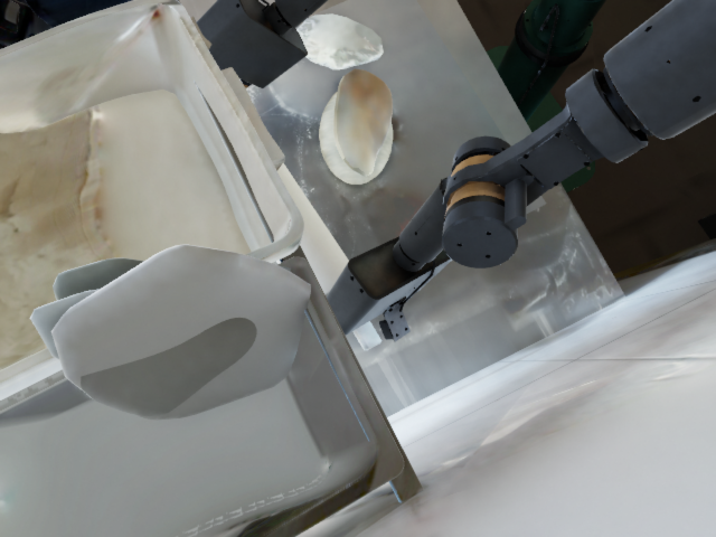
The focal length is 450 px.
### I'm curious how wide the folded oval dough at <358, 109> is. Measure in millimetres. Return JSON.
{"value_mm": 83}

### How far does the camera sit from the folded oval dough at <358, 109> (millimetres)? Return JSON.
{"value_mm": 634}

